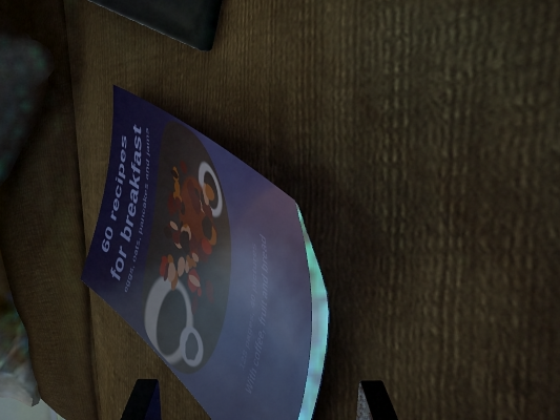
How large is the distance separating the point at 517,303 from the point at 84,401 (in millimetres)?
485

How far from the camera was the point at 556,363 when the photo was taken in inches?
6.12

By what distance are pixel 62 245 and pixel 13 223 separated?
0.077 metres

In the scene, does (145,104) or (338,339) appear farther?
(145,104)

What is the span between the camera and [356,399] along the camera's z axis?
20.7 centimetres

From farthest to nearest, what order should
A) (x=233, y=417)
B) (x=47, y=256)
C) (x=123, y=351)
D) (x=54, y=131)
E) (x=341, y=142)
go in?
1. (x=47, y=256)
2. (x=54, y=131)
3. (x=123, y=351)
4. (x=233, y=417)
5. (x=341, y=142)

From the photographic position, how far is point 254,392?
0.229 m

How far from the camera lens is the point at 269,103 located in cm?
22.8

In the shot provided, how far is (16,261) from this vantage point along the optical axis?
500 millimetres

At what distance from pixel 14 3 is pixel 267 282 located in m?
0.536

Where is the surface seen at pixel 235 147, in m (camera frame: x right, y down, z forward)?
(-0.025, -0.035, 0.251)

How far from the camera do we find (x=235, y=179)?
19.9cm

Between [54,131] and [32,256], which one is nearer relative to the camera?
[54,131]

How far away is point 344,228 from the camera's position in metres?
0.205

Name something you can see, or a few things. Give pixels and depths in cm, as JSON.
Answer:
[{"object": "paperback", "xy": [223, 310], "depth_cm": 24.7}]

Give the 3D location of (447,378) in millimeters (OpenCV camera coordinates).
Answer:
(65, 66, 179)

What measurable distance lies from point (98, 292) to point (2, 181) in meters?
0.243

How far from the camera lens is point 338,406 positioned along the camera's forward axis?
213 millimetres
